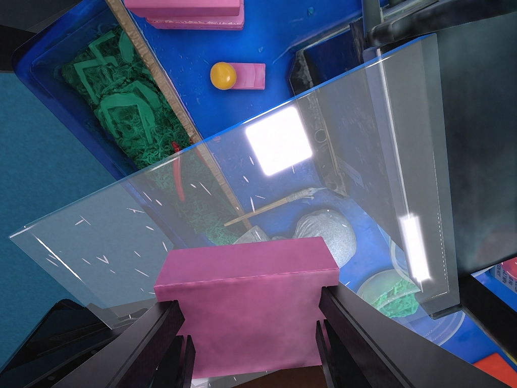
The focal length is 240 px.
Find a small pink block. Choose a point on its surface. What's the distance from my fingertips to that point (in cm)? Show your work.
Where the fingertips would meet: pixel (250, 289), depth ≈ 9.3 cm
Small pink block: pixel (219, 70), depth ≈ 19.2 cm
Forward = object depth - fingertip depth = 19.2 - 9.3 = 9.9 cm
Right of the fingertips ≈ -2.8 cm
Down from the fingertips ≈ -13.6 cm
Straight-line distance = √(forward² + right² + down²) = √(9.9² + (-2.8)² + (-13.6)²) = 17.1 cm
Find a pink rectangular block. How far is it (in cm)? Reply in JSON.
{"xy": [263, 308], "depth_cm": 7.9}
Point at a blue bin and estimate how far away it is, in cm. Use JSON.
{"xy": [38, 55], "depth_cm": 24.5}
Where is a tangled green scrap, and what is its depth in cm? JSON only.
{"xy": [153, 157], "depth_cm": 34.4}
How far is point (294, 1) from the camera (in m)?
0.194
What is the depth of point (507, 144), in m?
0.104
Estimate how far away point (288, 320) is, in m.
0.082
